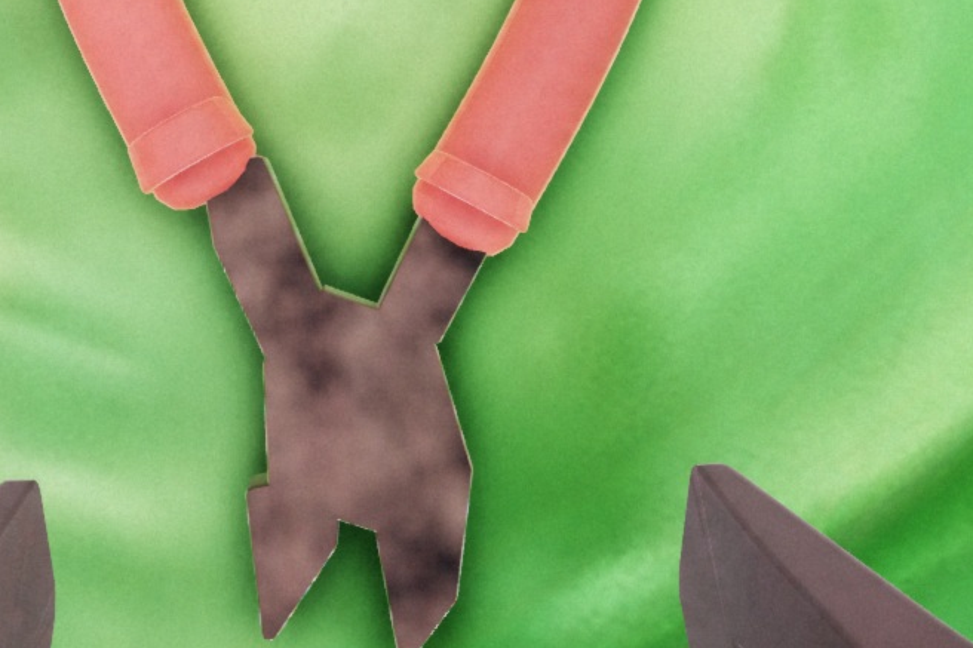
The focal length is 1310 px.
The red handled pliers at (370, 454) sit 7.1 centimeters from the gripper's fingertips.
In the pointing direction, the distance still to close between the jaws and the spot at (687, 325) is 7.4 centimeters.
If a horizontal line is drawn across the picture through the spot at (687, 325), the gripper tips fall below it.
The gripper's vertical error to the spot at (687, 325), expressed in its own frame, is 3.0 centimeters down.
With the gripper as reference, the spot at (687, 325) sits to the right.
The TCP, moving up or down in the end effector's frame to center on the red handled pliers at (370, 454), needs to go 4.1 centimeters down.
